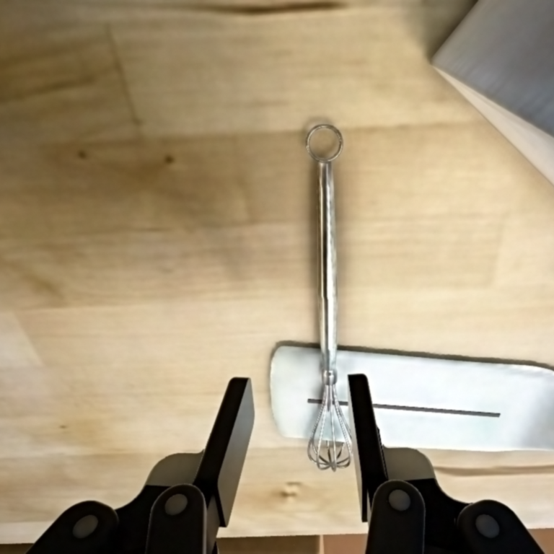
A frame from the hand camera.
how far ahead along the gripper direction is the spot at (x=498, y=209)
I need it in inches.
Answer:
1.7 in
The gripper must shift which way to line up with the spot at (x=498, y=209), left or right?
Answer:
right
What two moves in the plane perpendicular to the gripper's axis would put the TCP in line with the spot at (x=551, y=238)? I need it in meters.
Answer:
0.095 m right and 0.038 m up
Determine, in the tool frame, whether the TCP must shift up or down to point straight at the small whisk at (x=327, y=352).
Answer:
down
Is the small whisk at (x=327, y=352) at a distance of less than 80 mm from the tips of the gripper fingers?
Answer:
yes
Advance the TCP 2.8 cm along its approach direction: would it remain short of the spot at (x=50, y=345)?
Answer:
yes
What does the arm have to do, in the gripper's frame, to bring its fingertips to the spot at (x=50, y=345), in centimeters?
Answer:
11.6 cm left, 1.6 cm down and 4.5 cm forward
